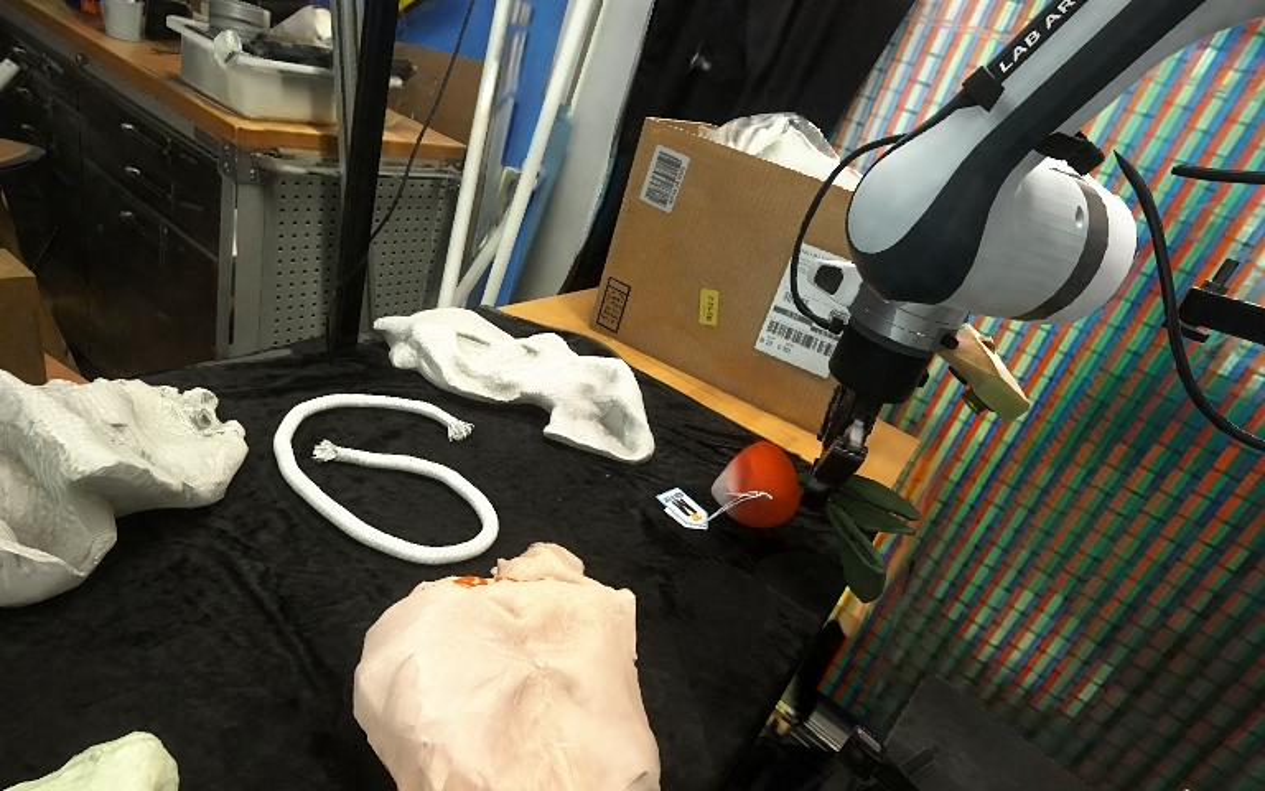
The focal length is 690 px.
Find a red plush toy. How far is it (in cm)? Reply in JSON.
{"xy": [743, 493], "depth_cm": 60.7}
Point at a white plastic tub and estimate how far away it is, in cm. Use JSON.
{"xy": [315, 96], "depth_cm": 128.0}
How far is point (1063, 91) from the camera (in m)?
0.328
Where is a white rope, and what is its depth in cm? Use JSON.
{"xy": [455, 483], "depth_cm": 60.7}
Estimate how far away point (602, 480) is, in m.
0.697
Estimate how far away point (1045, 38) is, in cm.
33.9
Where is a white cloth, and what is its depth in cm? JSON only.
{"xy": [583, 417], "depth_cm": 76.1}
